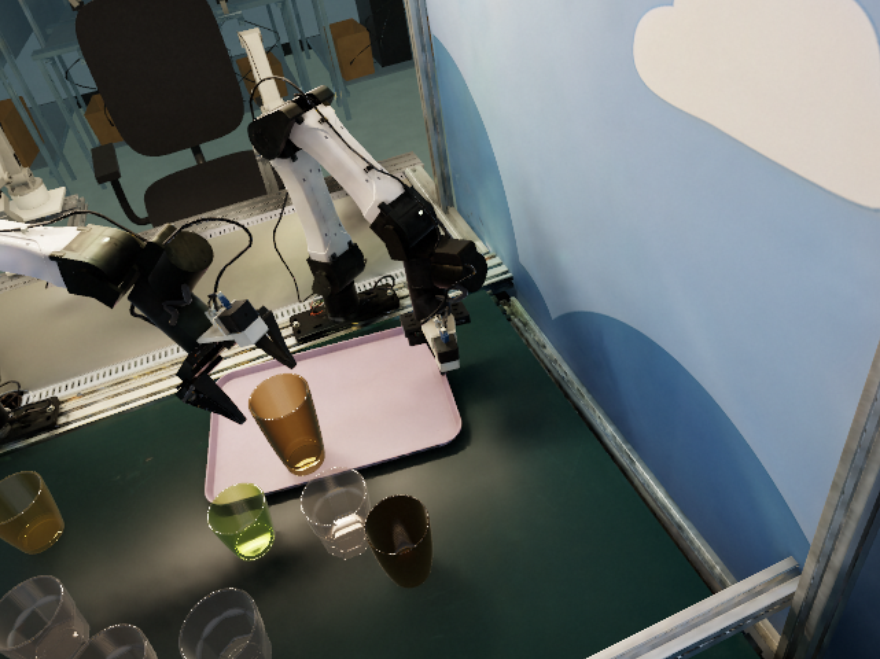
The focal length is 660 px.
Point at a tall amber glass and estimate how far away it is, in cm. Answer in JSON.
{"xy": [297, 444], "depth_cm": 89.2}
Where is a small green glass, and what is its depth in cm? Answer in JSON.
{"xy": [239, 505], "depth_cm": 87.4}
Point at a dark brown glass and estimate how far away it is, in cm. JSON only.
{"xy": [390, 542], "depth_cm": 81.6}
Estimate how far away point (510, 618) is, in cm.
75.0
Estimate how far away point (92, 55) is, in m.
2.220
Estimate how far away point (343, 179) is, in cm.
95.1
